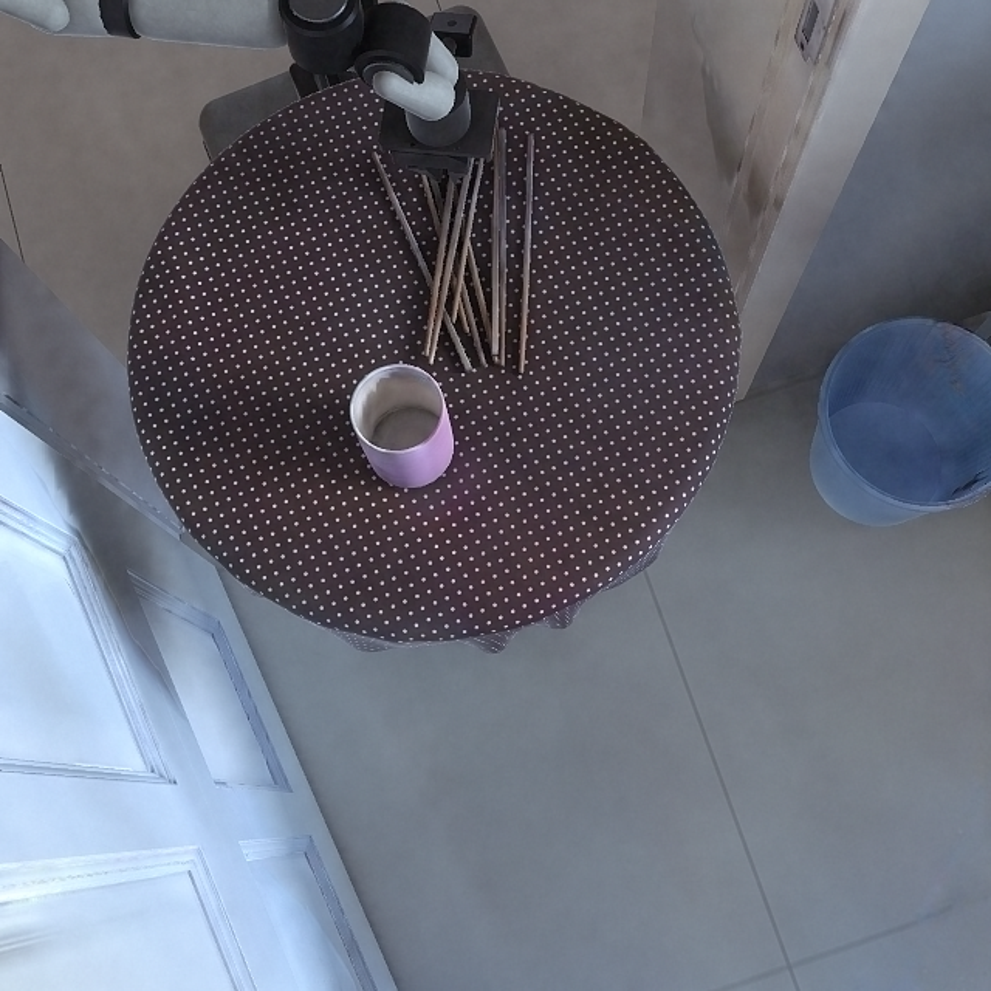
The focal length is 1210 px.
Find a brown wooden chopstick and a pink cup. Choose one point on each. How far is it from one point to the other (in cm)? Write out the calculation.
Brown wooden chopstick: at (431, 316), depth ~ 116.5 cm
Pink cup: at (406, 428), depth ~ 114.6 cm
Gap across the image ~ 11.1 cm
Depth gap = 116.5 - 114.6 = 1.9 cm
Straight-line distance = sqrt(gap across the image**2 + depth gap**2) = sqrt(11.1**2 + 1.9**2) = 11.3 cm
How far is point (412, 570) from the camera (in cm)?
111.3
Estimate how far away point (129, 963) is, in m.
0.835
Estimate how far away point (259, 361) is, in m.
1.174
